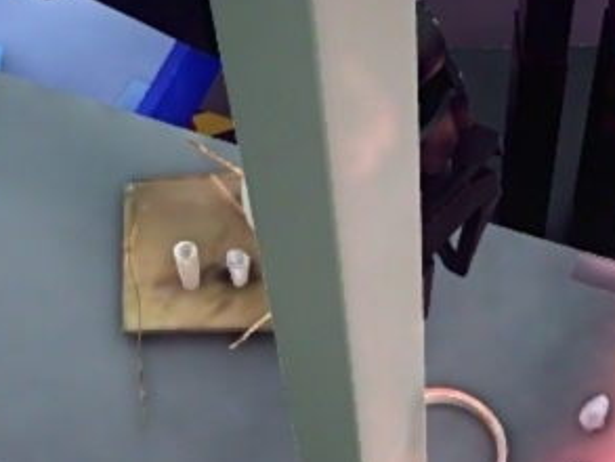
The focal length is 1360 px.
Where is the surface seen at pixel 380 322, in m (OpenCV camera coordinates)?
(0.025, 0.031, 0.456)

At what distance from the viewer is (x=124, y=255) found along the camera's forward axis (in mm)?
968

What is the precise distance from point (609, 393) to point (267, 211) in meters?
0.550

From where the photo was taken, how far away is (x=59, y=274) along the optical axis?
977 millimetres

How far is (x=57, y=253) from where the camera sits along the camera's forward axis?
3.240ft

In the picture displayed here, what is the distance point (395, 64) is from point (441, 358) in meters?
0.567

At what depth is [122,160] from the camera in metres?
1.031

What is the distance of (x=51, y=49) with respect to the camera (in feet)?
4.876

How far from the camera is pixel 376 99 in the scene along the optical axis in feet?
1.209

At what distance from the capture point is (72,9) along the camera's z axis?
4.979ft

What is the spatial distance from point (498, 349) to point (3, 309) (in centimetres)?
34.7

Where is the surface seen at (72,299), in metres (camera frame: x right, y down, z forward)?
(-0.166, 0.048, 0.964)

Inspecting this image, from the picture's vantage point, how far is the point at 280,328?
0.458 m

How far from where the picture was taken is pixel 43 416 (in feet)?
2.997

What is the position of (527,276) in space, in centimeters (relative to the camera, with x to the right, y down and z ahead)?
(15.4, 3.2, 95.0)
